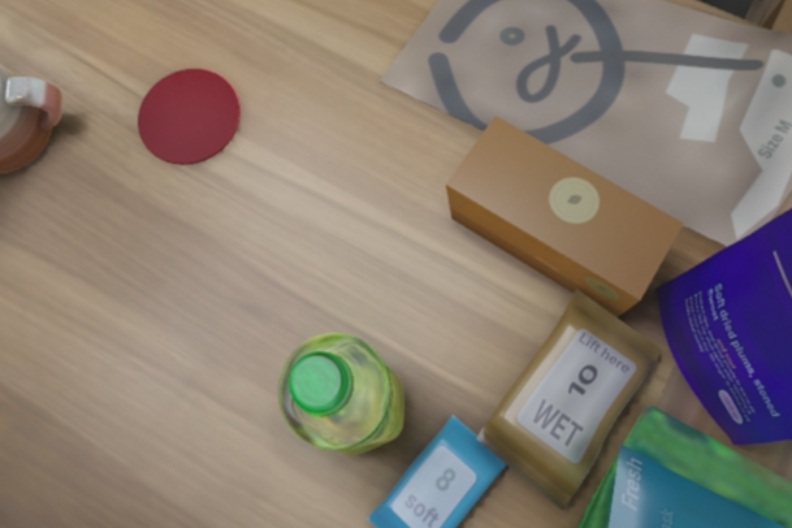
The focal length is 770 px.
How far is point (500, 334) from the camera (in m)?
0.57
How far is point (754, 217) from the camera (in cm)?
58.3
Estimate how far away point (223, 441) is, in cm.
56.3
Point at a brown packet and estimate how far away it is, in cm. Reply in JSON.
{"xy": [580, 367], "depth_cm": 52.9}
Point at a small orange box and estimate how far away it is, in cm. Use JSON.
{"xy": [587, 229], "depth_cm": 51.4}
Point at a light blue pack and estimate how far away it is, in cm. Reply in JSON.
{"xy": [468, 472], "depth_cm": 52.4}
